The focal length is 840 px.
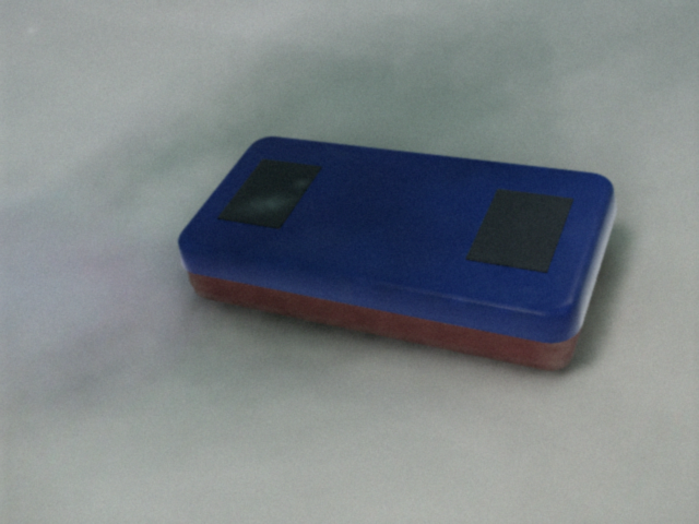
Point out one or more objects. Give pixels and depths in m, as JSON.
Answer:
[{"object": "eraser", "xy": [441, 230], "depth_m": 0.218}]

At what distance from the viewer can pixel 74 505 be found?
0.668 feet

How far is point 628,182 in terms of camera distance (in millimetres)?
255

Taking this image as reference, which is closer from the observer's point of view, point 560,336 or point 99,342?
point 560,336

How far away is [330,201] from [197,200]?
6.9 centimetres

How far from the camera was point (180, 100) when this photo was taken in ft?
1.104

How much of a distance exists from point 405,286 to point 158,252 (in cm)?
9.8

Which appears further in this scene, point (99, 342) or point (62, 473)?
point (99, 342)

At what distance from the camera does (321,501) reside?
19.3cm

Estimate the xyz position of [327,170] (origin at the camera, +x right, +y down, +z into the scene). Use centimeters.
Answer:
(-0.7, -2.7, 24.6)

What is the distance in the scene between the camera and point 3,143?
336mm

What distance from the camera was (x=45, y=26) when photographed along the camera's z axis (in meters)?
0.411

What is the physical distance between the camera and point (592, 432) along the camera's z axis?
0.194m

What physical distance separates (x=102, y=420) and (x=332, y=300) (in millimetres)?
69

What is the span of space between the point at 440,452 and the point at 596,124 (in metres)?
0.136

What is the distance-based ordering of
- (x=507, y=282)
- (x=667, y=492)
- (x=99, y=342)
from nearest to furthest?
1. (x=667, y=492)
2. (x=507, y=282)
3. (x=99, y=342)

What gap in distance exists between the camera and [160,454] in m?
0.211

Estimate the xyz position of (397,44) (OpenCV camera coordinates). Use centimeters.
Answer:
(1.9, -8.8, 34.0)
